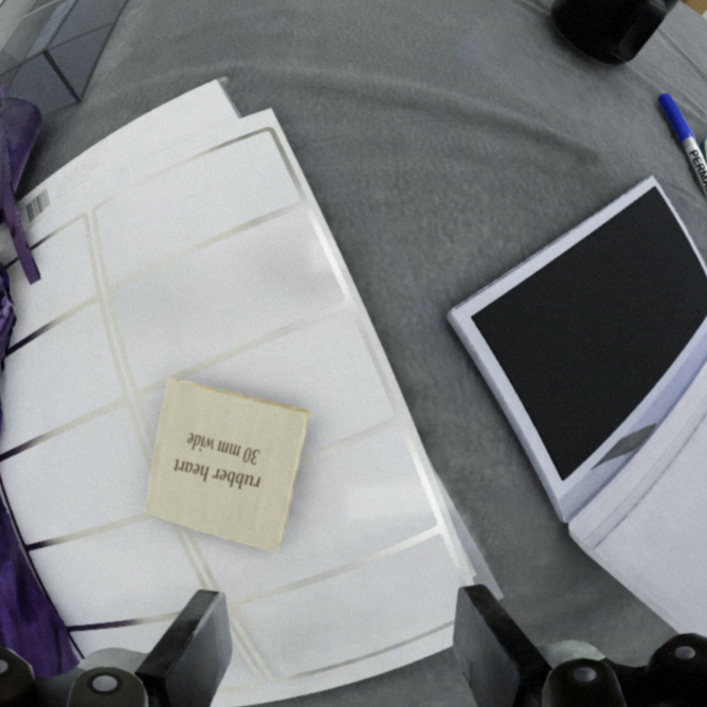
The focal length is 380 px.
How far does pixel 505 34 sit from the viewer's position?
0.630 feet

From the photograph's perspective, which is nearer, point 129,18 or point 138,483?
point 138,483

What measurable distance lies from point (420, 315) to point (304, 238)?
60mm

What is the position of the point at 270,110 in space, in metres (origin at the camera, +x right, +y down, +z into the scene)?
(-0.041, -0.125, 0.164)

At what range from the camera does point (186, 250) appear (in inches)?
5.97

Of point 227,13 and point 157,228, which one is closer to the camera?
point 157,228

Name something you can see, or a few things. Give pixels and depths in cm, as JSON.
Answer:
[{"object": "tan stamp block", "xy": [222, 457], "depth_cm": 11.8}, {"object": "black mug", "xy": [598, 36], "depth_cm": 16.8}, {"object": "silver marker", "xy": [702, 166], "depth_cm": 18.0}]

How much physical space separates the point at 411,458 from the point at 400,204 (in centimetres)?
11.3

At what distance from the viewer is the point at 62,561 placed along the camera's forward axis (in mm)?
128

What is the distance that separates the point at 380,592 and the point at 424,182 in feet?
0.62

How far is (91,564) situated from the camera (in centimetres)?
13.0

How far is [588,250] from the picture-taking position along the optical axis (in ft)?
0.53

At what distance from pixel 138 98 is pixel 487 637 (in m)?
0.28

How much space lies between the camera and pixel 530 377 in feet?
0.49

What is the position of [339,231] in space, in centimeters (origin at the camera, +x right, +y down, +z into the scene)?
(-0.6, -5.4, 16.2)

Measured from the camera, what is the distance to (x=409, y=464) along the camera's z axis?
147mm

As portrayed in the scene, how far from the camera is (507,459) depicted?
15.4 cm

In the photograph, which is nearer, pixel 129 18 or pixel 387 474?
pixel 387 474
